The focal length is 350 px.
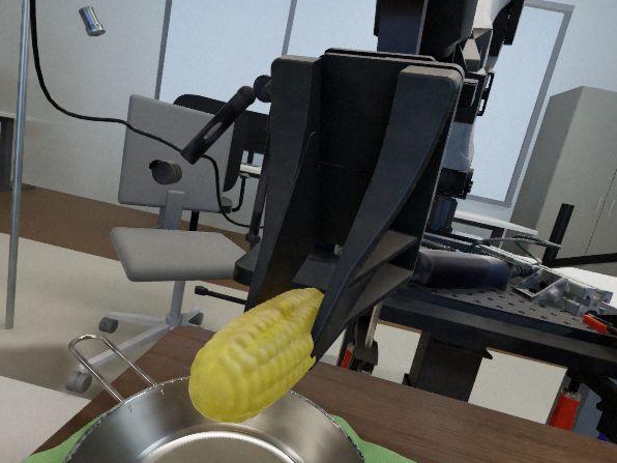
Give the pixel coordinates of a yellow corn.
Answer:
(224, 365)

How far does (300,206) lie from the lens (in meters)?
0.169

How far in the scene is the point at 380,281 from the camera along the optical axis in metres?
0.179

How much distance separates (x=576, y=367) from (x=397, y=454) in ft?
0.842

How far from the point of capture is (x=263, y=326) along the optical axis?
123mm

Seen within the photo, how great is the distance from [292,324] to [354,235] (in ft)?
0.138

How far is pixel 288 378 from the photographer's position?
12.1 centimetres

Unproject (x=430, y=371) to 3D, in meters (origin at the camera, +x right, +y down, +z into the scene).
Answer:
(0.159, 0.183, 0.472)

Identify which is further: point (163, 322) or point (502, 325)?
point (163, 322)

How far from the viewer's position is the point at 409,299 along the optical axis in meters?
0.409

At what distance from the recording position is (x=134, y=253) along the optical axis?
110.2cm

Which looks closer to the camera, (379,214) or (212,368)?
(212,368)

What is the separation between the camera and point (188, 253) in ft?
3.999

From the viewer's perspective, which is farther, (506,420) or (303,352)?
(506,420)

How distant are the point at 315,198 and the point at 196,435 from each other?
0.149 m

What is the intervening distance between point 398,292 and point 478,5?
0.289 m

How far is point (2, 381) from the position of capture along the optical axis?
1.104 m

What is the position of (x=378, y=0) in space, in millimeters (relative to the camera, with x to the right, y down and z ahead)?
(41, -135, 205)
